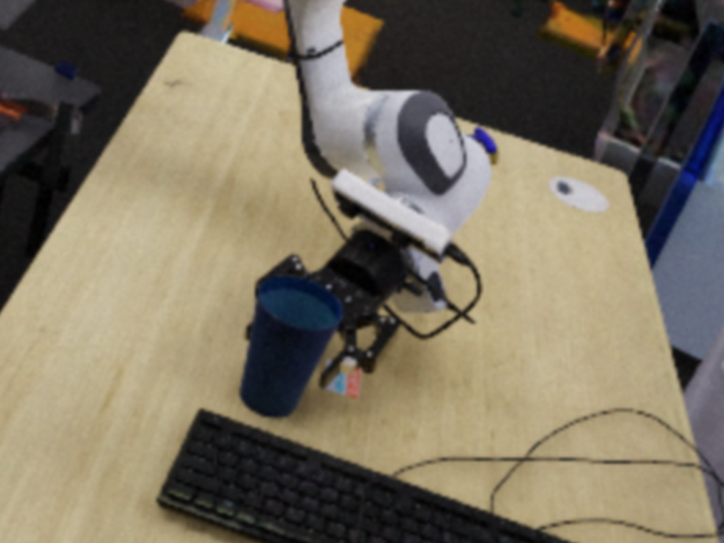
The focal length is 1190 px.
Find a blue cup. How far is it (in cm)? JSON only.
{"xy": [297, 333], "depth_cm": 110.4}
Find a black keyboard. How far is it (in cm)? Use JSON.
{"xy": [308, 505], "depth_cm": 104.9}
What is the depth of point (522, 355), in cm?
140.2
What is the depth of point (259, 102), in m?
1.77
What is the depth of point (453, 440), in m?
1.23
